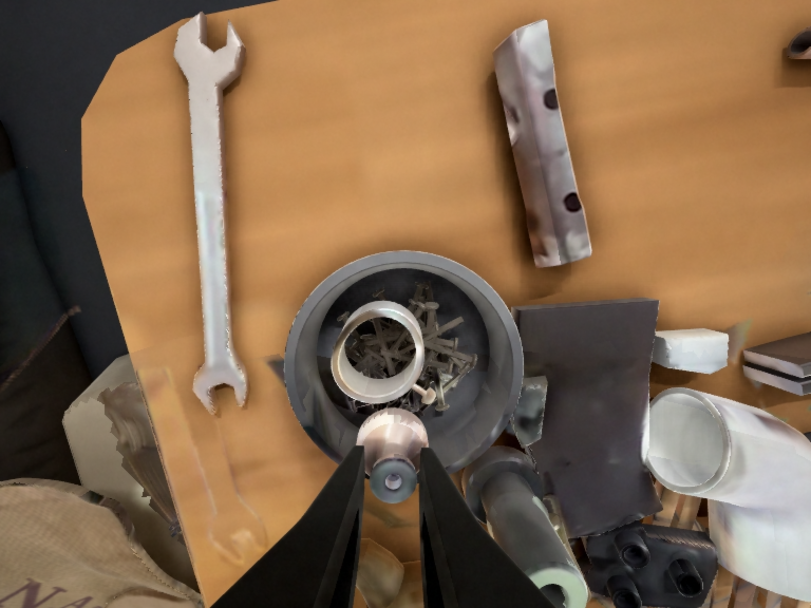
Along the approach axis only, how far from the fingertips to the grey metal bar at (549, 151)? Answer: 4.8 centimeters
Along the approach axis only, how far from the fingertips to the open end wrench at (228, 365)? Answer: 4.1 centimeters
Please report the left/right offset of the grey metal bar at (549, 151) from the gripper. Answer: right: 5.0 centimeters
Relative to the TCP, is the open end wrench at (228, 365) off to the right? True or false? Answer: false
